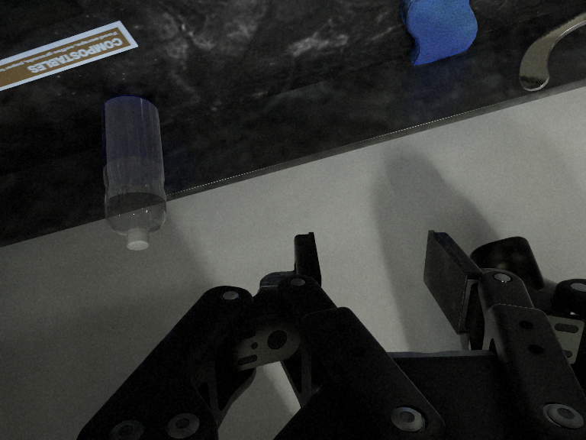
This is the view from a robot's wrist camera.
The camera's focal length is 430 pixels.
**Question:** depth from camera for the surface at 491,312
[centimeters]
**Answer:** 10.5

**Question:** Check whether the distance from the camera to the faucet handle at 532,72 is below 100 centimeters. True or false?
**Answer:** true

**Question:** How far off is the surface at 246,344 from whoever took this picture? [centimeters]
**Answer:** 11.7

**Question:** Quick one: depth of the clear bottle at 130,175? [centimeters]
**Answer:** 46.1

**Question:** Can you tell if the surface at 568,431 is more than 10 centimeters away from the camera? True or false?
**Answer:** false

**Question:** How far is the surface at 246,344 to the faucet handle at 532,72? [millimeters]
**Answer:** 483

